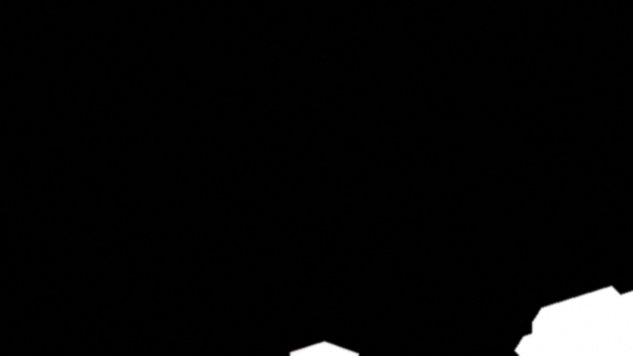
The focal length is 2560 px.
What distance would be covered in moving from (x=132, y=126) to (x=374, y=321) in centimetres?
52.3

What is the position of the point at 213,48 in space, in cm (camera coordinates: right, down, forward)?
(-17.0, -21.3, 421.1)

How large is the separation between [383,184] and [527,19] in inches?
14.35

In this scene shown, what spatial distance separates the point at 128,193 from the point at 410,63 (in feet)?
1.710

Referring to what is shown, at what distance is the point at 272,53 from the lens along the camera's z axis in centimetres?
420.7

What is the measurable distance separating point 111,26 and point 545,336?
89.1 cm

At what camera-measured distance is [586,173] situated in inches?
166.30

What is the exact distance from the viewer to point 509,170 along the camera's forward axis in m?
4.229

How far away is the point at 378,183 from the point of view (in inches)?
167.14

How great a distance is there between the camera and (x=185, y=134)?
424.4 cm

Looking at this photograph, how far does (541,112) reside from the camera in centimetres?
420.6

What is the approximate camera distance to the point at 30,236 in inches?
169.12

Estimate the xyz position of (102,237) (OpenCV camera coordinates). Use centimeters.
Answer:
(-35.9, 10.0, 429.0)

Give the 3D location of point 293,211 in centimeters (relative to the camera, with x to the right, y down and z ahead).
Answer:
(-3.9, 5.5, 426.3)

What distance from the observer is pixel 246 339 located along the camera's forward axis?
4.315 meters

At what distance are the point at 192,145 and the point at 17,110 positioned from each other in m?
0.297

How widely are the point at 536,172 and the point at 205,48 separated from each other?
1.917 ft

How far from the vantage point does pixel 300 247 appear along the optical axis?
4.276 m
